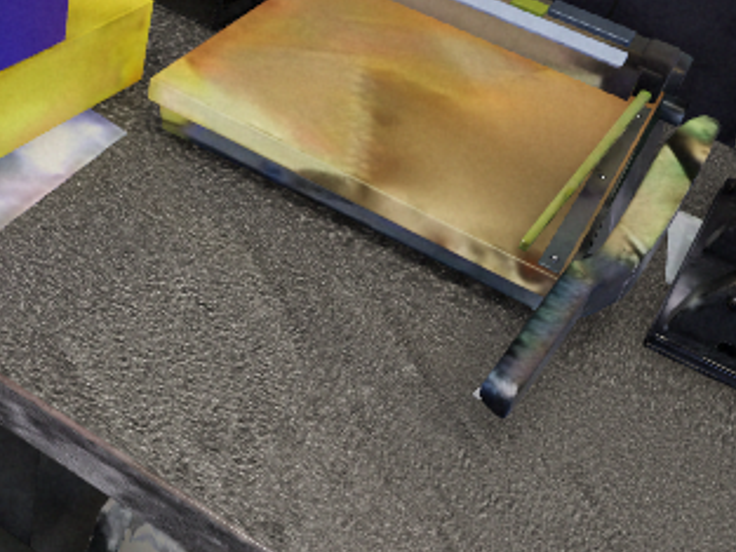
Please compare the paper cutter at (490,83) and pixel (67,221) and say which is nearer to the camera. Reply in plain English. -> Of the paper cutter at (490,83) and pixel (67,221), the lower depth value goes to pixel (67,221).
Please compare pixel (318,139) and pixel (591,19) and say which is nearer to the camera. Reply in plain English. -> Of pixel (318,139) and pixel (591,19), the lower depth value goes to pixel (318,139).
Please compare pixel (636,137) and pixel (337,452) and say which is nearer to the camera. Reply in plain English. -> Of pixel (636,137) and pixel (337,452), the lower depth value goes to pixel (337,452).
